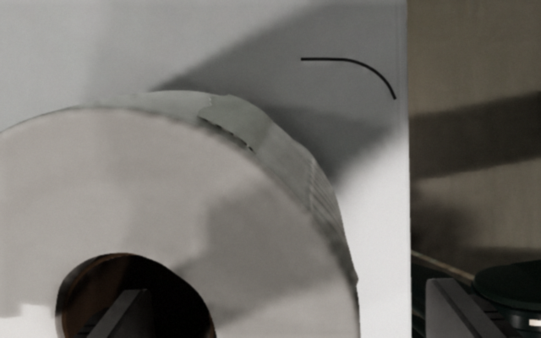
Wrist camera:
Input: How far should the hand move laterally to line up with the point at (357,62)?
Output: Right by 3 centimeters.
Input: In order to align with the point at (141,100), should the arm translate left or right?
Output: Left.
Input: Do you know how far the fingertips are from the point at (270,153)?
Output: 5 centimeters.
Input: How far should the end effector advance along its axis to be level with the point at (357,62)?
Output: 9 centimeters.
